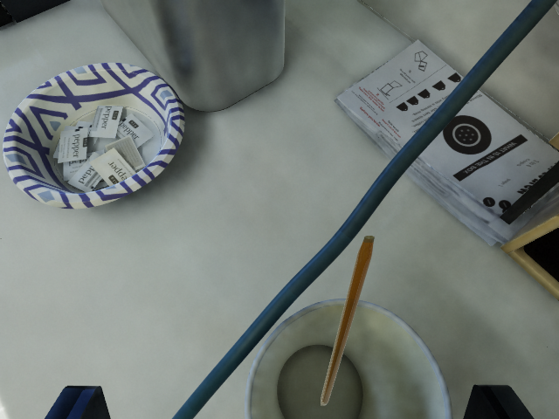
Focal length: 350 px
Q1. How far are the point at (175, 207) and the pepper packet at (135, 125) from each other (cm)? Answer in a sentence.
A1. In the real scene, the point at (175, 207) and the pepper packet at (135, 125) are separated by 9.9 centimeters, point to point.

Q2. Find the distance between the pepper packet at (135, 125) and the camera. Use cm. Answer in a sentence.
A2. The camera's distance to the pepper packet at (135, 125) comes out to 34.5 centimeters.

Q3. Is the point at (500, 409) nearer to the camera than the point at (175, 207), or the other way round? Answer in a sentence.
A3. The nearer to the camera, of the point at (175, 207) and the point at (500, 409), is the point at (500, 409).

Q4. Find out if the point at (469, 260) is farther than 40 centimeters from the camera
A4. No

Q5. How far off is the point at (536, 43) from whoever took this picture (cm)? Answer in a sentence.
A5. The range from the camera to the point at (536, 43) is 30.4 centimeters.

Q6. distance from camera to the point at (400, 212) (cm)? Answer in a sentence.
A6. The distance between the lens and the point at (400, 212) is 31.5 centimeters.

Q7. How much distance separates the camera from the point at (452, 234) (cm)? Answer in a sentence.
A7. In this image, the depth of the point at (452, 234) is roughly 30.7 centimeters.

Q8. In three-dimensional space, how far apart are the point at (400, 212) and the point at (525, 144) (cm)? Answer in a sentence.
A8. The estimated distance from the point at (525, 144) to the point at (400, 212) is 14.4 centimeters.

